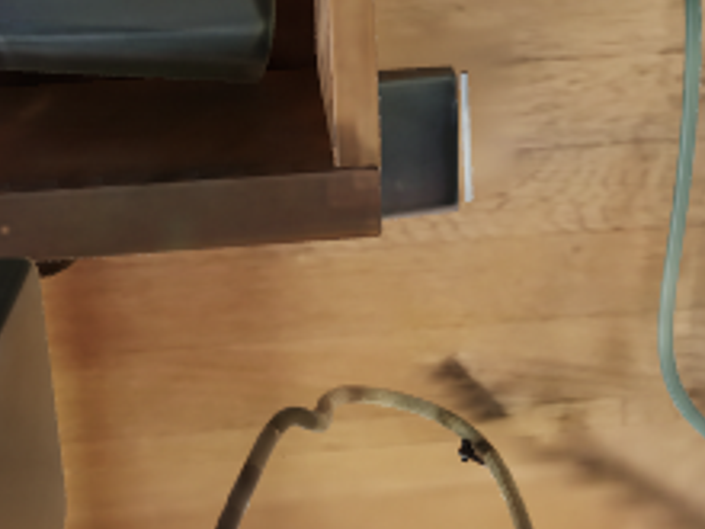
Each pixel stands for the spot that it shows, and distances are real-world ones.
line length the point at column 120, row 351 to the point at column 322, row 472 = 0.4 ft
direct distance the point at column 328, row 306–the point at column 533, row 363 = 0.4 ft
depth to the point at column 671, row 149 = 4.3 ft
point-to-point distance the point at column 671, row 149–the point at column 501, row 226 = 0.3 ft
